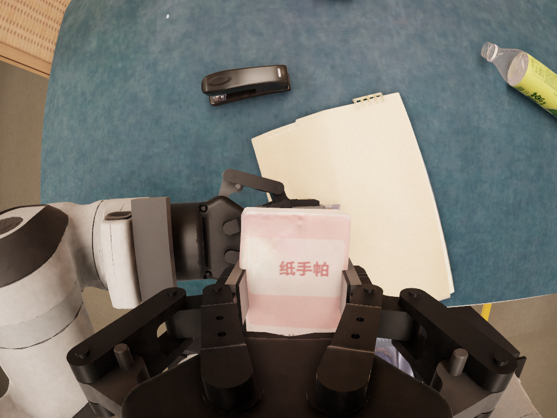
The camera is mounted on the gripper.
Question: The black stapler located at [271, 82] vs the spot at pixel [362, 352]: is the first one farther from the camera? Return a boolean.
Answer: True

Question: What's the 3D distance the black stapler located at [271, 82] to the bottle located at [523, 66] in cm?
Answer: 36.3 centimeters

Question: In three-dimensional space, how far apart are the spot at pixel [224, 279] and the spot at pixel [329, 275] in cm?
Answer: 5.1 centimeters

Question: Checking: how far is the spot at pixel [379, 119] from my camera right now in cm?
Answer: 34.8 centimeters

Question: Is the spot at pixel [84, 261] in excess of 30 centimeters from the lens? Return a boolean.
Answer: False

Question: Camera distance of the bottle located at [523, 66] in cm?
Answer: 25.4 centimeters

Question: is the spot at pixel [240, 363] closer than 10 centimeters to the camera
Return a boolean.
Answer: True

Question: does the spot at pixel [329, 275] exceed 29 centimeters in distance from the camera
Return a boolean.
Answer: False

